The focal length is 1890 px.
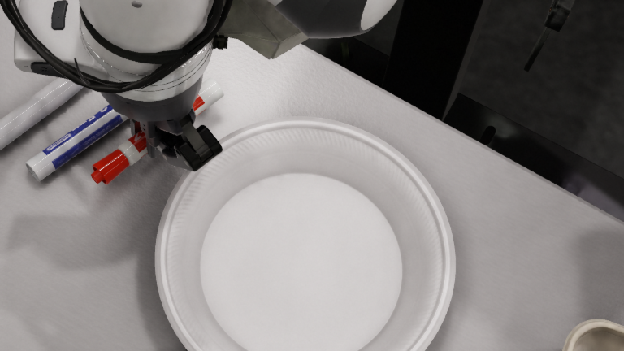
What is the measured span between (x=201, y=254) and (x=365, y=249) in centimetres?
12.5

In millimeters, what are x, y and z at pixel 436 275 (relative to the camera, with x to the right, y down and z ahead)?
(94, 75, 1415)

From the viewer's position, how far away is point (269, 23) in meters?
1.280

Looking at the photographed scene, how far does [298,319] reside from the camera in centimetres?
141.7

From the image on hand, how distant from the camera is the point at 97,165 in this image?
4.661ft

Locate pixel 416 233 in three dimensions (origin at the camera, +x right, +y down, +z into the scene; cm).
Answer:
(7.9, 4.4, 143.4)

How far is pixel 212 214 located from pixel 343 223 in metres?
0.101

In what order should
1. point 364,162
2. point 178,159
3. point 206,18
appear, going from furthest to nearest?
1. point 364,162
2. point 178,159
3. point 206,18

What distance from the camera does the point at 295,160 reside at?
145.3 cm

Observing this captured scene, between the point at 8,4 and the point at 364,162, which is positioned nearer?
the point at 8,4

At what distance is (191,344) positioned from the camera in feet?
4.519

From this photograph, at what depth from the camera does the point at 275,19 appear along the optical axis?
1.284m

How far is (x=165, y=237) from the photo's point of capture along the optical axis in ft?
4.602

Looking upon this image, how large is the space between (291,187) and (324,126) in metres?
0.054

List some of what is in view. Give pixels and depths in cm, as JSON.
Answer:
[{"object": "white marker", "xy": [60, 92], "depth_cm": 145.4}]

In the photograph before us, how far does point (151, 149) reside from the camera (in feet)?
4.662

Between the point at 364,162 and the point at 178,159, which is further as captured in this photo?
the point at 364,162

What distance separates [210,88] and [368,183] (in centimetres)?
14.2
